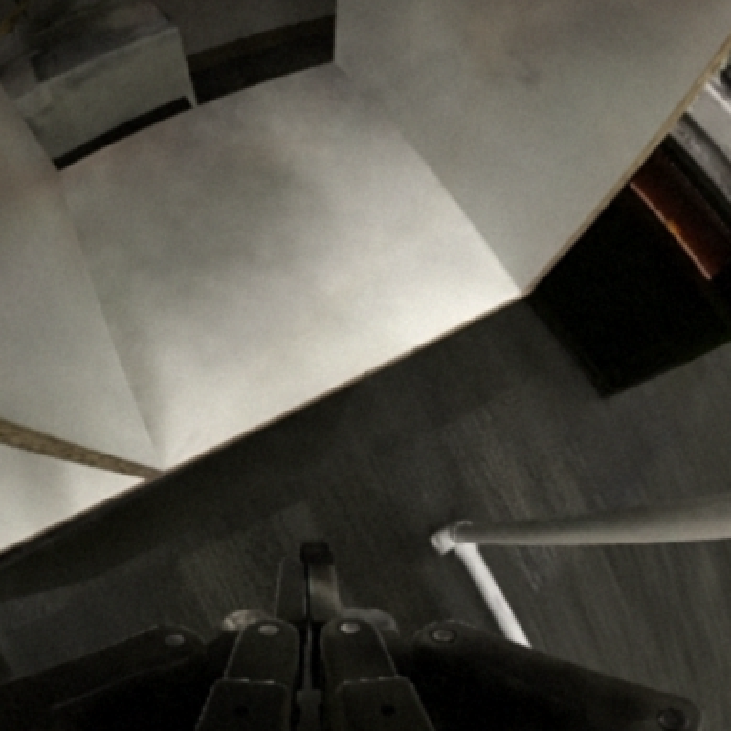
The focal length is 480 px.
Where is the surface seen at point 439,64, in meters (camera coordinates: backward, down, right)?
(-0.289, -0.212, 0.059)

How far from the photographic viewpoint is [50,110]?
615 mm

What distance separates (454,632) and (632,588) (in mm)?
1009

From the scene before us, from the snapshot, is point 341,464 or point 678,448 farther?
point 678,448

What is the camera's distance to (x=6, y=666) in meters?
0.605

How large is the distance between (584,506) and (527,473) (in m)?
0.149

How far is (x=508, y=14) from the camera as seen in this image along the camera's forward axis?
8.33 inches

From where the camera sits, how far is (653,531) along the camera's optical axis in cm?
32.0

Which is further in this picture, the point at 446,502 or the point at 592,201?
the point at 446,502

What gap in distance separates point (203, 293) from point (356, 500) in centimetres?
58.3

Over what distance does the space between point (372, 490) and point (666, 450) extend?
26.93 inches

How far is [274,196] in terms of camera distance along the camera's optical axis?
352 mm

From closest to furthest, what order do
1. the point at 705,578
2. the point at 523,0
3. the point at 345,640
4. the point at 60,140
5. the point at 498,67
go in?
the point at 345,640, the point at 523,0, the point at 498,67, the point at 60,140, the point at 705,578

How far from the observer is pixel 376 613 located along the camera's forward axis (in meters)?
0.101

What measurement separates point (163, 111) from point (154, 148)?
7.1cm

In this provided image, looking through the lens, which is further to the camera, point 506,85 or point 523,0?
point 506,85

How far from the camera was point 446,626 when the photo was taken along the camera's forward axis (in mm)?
86

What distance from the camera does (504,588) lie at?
797mm

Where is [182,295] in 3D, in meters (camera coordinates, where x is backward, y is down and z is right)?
(-0.318, -0.051, -0.129)

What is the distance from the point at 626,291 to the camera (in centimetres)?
72.3

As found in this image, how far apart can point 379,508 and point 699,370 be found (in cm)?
87.3

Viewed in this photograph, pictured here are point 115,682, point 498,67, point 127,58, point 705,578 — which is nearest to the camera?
point 115,682

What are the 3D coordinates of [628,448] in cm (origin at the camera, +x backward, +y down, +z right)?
(-91.1, 16.8, 57.2)
